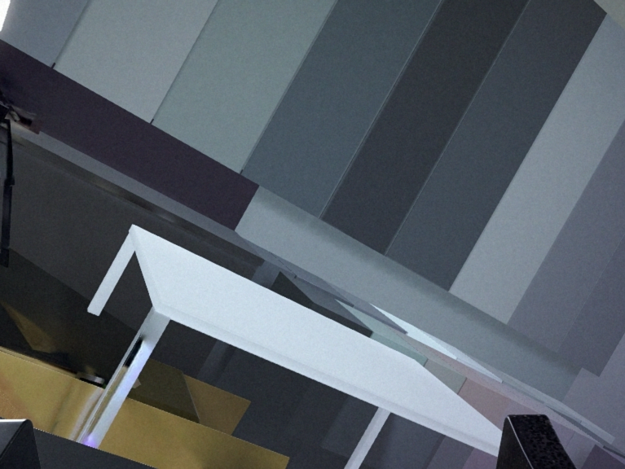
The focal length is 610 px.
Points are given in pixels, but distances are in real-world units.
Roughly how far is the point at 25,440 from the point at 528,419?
0.09 metres

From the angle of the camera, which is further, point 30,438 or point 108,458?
point 108,458

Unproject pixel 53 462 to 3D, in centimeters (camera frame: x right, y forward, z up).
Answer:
(-20.6, 48.6, -18.1)

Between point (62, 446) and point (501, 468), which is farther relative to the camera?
point (62, 446)

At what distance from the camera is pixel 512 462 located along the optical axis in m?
0.11

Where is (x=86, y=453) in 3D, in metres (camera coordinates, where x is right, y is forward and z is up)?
(-0.193, 0.522, -0.188)

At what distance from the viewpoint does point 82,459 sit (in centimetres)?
51.0

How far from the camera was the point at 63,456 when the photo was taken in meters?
0.50

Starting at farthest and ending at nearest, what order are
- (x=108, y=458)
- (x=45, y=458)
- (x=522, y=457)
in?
(x=108, y=458) → (x=45, y=458) → (x=522, y=457)

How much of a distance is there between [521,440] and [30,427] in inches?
3.39

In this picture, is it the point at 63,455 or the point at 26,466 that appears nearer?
the point at 26,466

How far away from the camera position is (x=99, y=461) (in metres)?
0.52

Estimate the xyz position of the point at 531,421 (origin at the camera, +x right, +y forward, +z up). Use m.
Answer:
(0.039, 0.108, -0.033)

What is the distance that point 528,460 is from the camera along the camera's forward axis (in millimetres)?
99

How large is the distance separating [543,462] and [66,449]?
501 millimetres

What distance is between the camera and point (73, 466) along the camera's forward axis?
1.624 ft

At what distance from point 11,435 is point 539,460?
88mm

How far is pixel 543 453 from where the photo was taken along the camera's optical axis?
0.10m

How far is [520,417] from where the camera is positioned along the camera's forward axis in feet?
0.36

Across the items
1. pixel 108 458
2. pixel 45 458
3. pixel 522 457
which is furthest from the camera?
pixel 108 458

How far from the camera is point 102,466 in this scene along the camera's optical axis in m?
0.52
